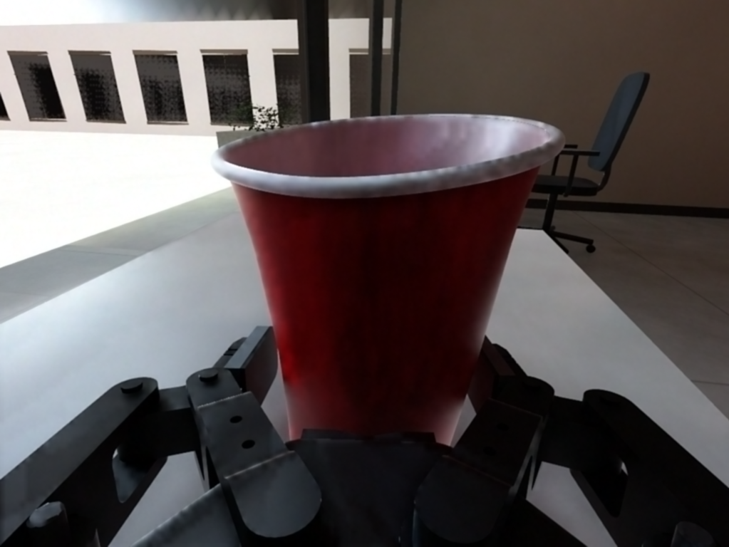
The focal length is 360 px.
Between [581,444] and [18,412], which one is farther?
[18,412]

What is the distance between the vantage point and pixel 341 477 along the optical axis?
0.234ft

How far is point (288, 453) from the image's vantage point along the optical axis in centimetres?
6.7

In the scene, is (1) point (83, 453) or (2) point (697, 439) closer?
(1) point (83, 453)

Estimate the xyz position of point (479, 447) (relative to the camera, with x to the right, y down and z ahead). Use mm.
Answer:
(23, 34, 72)

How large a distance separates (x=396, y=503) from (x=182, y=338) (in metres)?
0.190

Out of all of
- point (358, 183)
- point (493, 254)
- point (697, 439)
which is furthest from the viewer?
point (697, 439)

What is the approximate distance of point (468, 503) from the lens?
5.6cm

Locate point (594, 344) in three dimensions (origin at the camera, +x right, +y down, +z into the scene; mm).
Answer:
(139, 43, 220)

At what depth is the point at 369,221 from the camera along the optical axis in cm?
7.0

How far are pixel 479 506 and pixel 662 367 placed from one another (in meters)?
0.206

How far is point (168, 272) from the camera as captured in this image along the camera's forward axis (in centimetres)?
30.7

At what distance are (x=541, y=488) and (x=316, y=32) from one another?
122.3 cm

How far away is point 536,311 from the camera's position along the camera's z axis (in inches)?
10.09

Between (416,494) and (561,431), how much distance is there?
60 millimetres

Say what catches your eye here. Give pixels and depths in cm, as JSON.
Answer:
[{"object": "red cup", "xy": [392, 315], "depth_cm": 8.1}]

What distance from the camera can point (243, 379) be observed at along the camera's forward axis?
4.43 inches

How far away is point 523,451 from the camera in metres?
0.071
